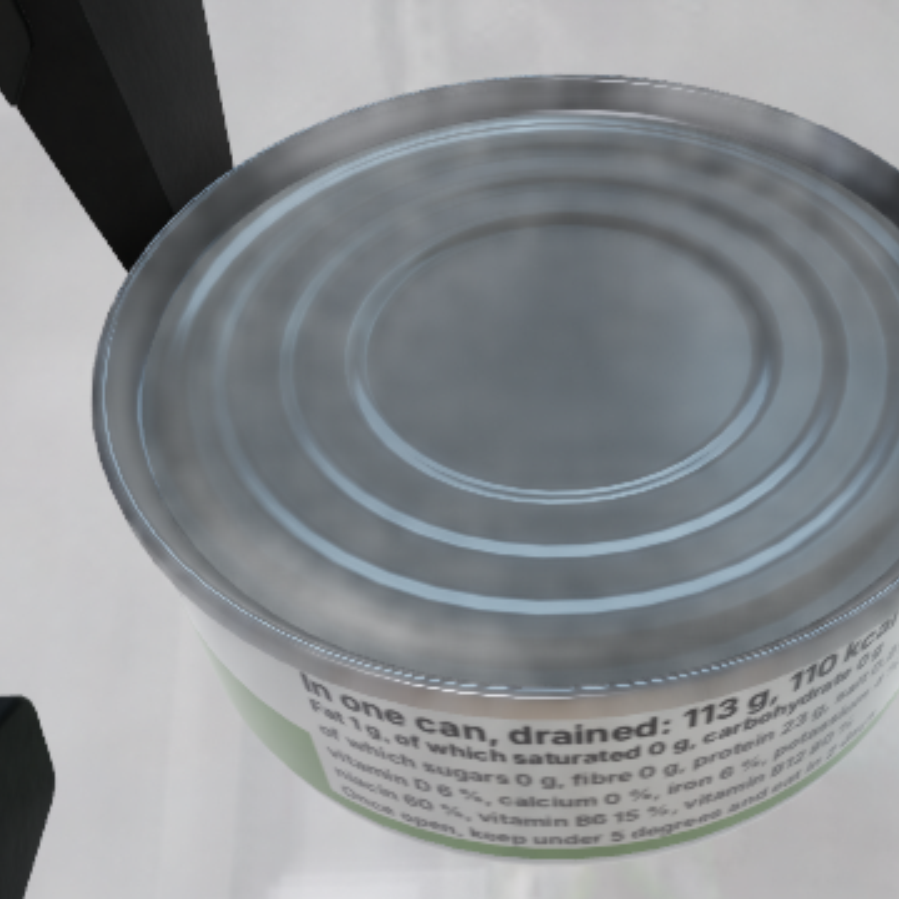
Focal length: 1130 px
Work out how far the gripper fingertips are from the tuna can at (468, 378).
4 centimeters
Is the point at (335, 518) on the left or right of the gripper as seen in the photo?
left
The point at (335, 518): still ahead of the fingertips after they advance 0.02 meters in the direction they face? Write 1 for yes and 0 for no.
0
